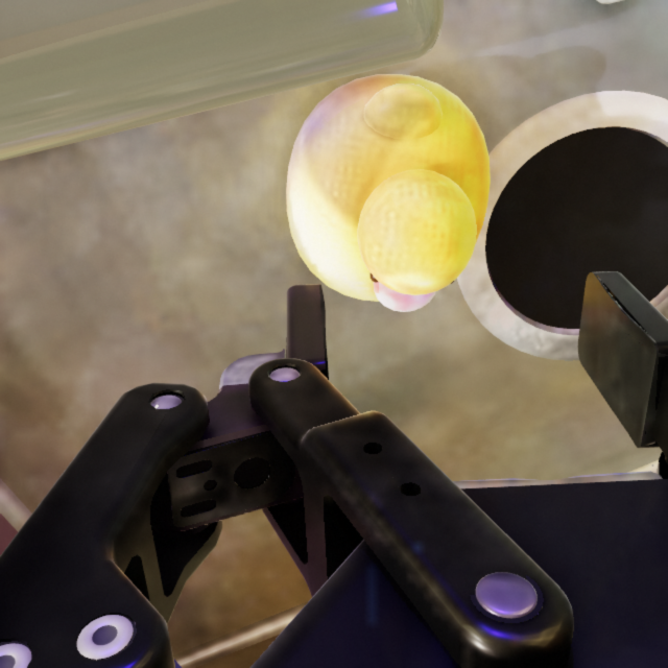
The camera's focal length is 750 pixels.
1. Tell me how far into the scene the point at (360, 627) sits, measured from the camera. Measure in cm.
About 7.7cm from the camera.
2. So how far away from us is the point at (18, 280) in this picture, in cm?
Approximately 27.6cm.
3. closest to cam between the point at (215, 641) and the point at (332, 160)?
Closer: the point at (332, 160)
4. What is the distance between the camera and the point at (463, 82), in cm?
About 25.2cm.
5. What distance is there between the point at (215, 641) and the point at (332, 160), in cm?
The distance is about 25.1cm.
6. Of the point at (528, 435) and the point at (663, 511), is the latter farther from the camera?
no
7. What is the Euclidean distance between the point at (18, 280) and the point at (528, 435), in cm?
Just about 21.3cm.
